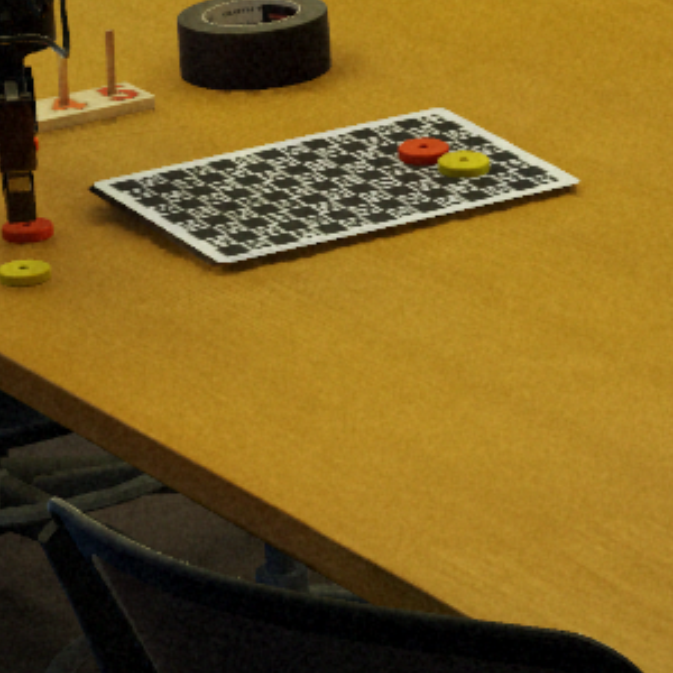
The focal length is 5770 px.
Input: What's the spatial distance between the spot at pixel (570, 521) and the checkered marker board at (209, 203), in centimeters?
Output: Looks like 71 centimeters.
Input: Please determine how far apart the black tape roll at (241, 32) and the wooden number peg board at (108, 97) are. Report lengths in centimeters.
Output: Just about 12 centimeters.
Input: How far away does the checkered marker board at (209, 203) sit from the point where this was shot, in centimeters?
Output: Its depth is about 418 centimeters.
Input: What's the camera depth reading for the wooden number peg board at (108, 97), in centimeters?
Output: It's about 448 centimeters away.
